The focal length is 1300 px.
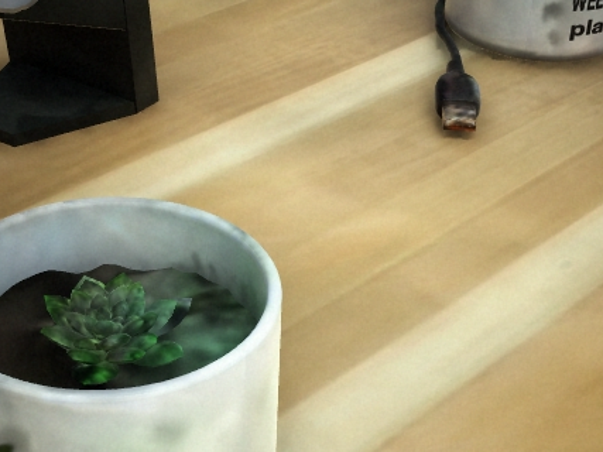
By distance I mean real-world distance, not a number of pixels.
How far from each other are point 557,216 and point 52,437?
22.2 centimetres

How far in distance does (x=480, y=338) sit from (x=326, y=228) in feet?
0.24

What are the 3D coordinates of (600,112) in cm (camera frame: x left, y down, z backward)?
(-11.7, -4.5, -50.8)

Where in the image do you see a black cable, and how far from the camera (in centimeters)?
(458, 103), 49.1 centimeters

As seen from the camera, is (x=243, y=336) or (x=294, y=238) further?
(x=294, y=238)

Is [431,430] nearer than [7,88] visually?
Yes

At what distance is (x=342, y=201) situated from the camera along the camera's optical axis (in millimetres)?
442

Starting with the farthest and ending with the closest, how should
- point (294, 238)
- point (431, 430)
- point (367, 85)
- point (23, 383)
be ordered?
point (367, 85) > point (294, 238) > point (431, 430) > point (23, 383)

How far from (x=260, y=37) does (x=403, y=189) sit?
0.444 feet

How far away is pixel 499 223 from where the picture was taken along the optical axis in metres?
0.43

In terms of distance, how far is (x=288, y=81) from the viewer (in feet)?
1.71

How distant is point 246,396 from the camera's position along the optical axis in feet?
0.94

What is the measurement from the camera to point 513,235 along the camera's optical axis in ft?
1.40

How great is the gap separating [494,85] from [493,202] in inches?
3.68

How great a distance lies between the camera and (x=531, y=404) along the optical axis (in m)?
0.35

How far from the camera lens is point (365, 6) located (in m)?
0.59

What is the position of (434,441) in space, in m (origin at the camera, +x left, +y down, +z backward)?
(-0.035, 0.056, -0.340)

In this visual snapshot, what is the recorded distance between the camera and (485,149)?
1.568 ft
